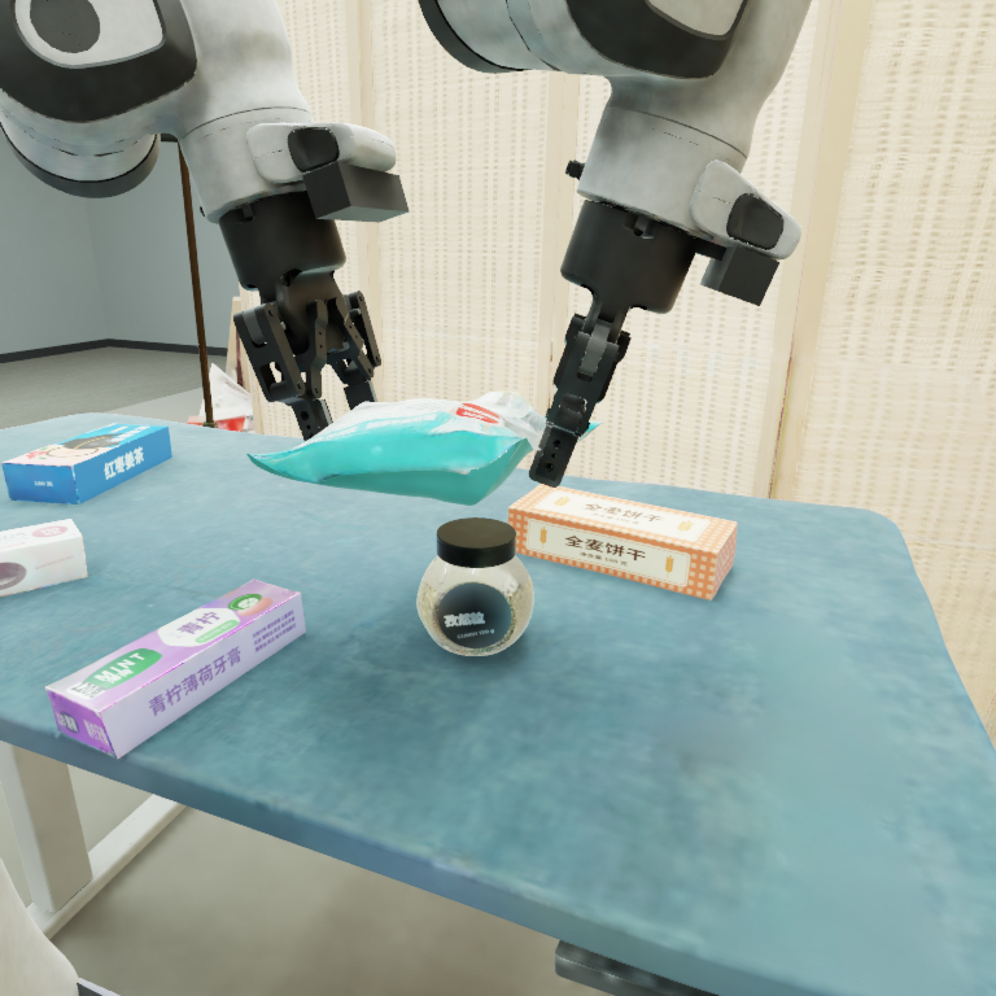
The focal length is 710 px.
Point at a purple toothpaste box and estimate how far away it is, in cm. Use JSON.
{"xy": [191, 669], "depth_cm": 50.4}
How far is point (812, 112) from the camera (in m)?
1.08
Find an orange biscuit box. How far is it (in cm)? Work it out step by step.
Position in the image: (606, 525)
Edge pixels: (508, 517), (732, 562)
Size in the image = √((732 − 508)² + (562 − 517)²) = 228 px
Real size ≈ 23.3 cm
Depth = focal length × real size ÷ size in the image = 710 × 23.3 ÷ 228 = 72.6 cm
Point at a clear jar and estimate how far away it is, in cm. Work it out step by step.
Position in the image: (483, 628)
Edge pixels: (416, 605), (533, 605)
Size in the image = 533 − 416 = 117 px
Real size ≈ 9.5 cm
Depth = focal length × real size ÷ size in the image = 710 × 9.5 ÷ 117 = 57.6 cm
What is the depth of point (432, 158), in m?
1.53
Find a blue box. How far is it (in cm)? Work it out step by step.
Position in the image: (75, 474)
Edge pixels: (7, 494), (169, 438)
Size in the image = √((169 − 7)² + (494 − 438)²) = 171 px
Real size ≈ 22.5 cm
Depth = focal length × real size ÷ size in the image = 710 × 22.5 ÷ 171 = 93.4 cm
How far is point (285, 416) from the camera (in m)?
2.01
